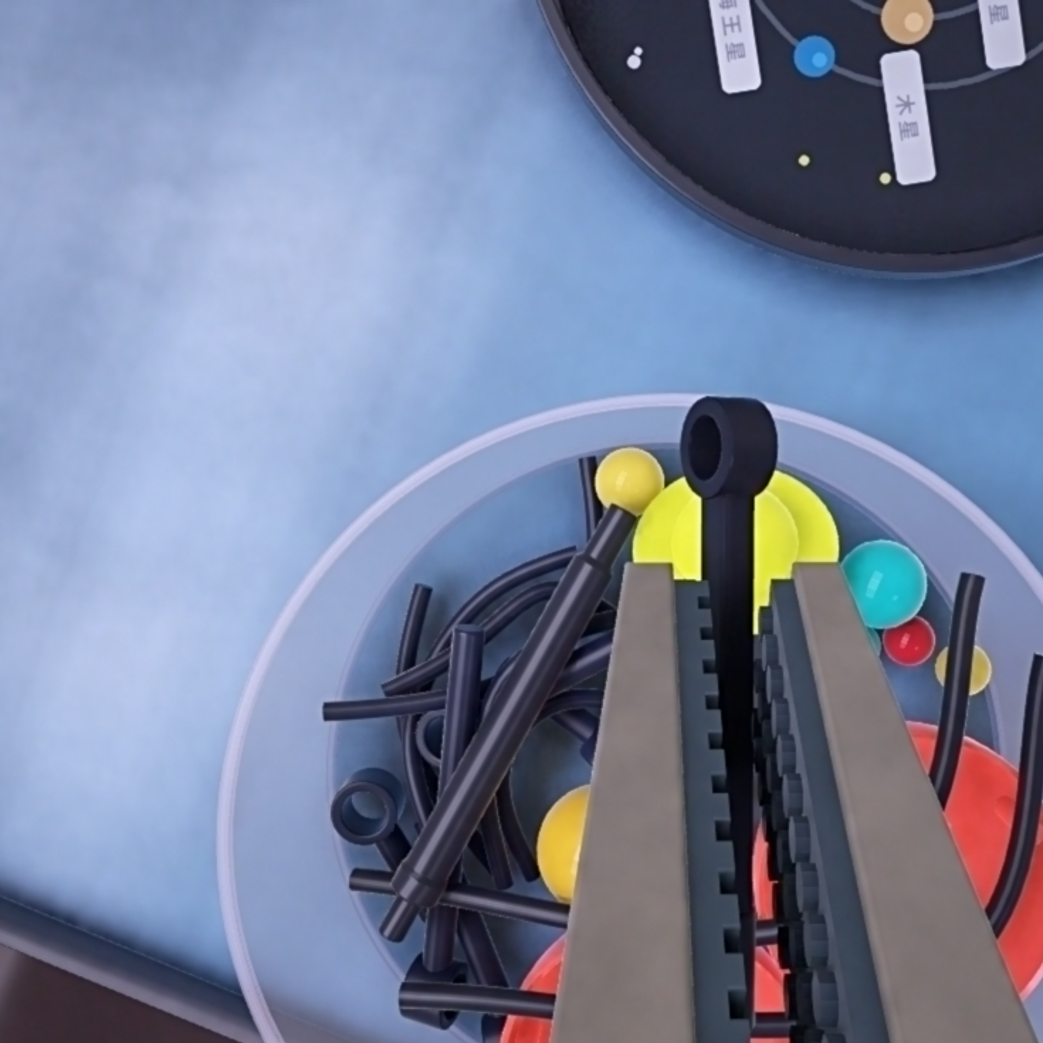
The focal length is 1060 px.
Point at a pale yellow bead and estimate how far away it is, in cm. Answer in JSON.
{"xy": [629, 473], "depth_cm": 16.8}
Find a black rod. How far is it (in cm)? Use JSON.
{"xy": [454, 820], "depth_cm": 16.2}
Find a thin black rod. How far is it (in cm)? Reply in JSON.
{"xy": [501, 870], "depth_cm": 17.4}
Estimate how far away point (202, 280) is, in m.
0.18
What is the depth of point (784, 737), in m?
0.08
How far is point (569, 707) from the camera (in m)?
0.17
